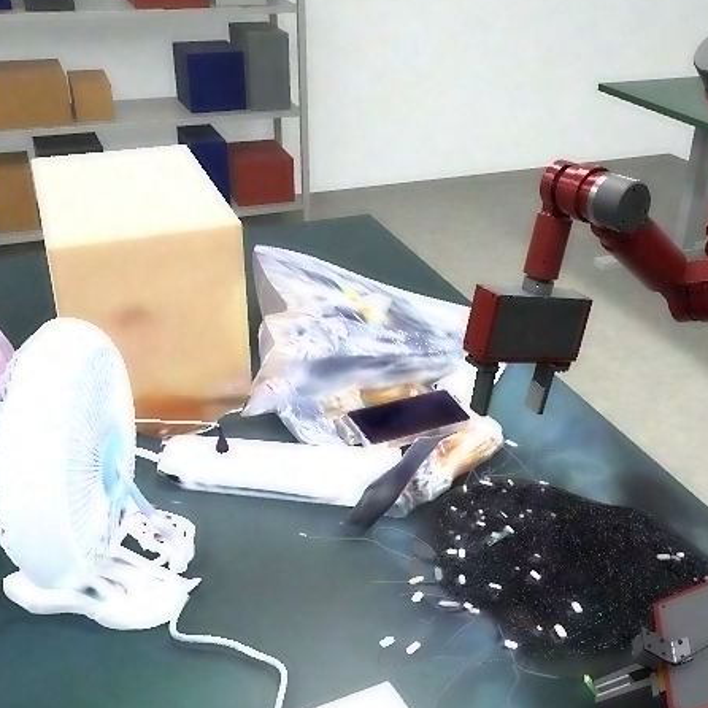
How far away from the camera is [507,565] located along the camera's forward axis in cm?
103.0

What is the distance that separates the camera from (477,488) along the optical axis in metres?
1.162

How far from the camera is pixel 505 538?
106.6 centimetres

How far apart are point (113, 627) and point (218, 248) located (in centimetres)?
50.9

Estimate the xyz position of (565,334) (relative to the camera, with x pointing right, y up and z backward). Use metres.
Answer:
(0.261, 0.024, -1.079)

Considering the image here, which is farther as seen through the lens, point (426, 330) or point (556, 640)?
point (426, 330)

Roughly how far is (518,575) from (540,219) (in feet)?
1.350

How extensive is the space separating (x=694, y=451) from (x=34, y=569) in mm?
2120

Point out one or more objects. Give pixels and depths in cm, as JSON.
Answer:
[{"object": "crumpled clear plastic bag", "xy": [303, 330], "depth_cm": 128.5}, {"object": "white desk fan", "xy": [54, 469], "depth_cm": 82.8}]

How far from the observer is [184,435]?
1.255 meters

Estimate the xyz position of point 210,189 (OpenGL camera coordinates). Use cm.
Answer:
(-21.1, 24.3, -133.7)

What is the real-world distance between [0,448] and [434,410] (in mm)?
636

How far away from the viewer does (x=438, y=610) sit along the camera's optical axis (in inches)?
38.57

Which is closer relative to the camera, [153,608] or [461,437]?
[153,608]

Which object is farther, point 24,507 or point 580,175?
point 580,175

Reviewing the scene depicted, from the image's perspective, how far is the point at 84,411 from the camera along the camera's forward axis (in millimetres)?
906

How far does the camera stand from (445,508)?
1.131 meters

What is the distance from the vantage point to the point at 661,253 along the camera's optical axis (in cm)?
104.4
